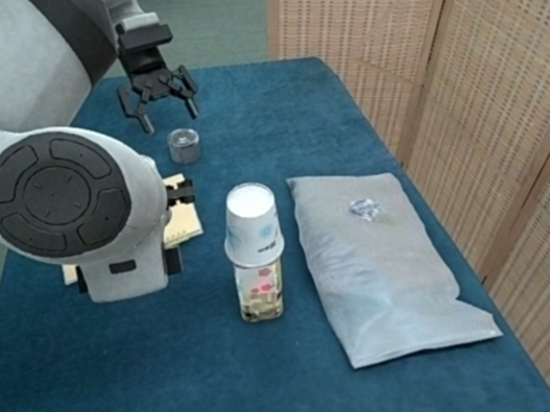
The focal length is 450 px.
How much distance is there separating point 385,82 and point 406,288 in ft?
3.083

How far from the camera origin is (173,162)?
886mm

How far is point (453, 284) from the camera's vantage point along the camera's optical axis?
0.637 metres

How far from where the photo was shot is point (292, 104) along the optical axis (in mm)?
1030

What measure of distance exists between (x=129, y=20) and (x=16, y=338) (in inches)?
20.57

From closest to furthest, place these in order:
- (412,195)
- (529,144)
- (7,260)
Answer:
(7,260) → (412,195) → (529,144)

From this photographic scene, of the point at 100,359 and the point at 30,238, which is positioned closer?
the point at 30,238

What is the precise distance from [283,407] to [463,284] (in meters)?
0.328

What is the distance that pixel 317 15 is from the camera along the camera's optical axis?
1249 millimetres

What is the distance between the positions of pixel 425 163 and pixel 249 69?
0.690m

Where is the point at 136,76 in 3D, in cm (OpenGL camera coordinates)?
(-25.4, 24.0, -84.1)

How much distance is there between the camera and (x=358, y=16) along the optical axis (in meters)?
1.247

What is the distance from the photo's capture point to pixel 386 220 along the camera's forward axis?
0.703 meters

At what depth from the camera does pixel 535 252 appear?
103.8 cm

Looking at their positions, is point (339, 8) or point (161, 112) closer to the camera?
point (161, 112)

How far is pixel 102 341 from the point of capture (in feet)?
2.030

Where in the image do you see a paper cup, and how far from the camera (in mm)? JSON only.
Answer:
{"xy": [247, 213], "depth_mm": 493}

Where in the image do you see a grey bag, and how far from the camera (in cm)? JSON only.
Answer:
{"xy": [411, 287], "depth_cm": 62.7}

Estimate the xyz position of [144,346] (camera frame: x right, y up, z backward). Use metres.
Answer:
(-0.171, -0.186, -0.612)
